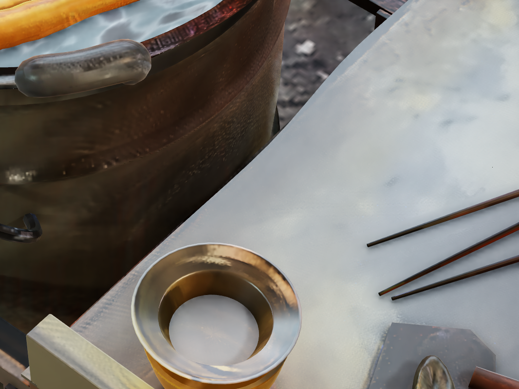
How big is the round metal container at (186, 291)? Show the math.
Physical size ≈ 14.4 cm
Edge pixels: (131, 313), (301, 313)
Size in the image = 301 - 131 = 170 px
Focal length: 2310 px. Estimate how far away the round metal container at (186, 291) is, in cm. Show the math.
Distance from the camera = focal length · physical size / size in the image = 2310 · 14.4 / 170 = 195.7 cm
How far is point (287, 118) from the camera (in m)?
3.23
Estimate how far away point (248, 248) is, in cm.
209.4
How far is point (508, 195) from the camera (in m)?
2.12
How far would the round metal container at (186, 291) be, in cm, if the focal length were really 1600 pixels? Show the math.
Distance from the camera = focal length · physical size / size in the image = 1600 · 14.4 / 170 = 135.5 cm
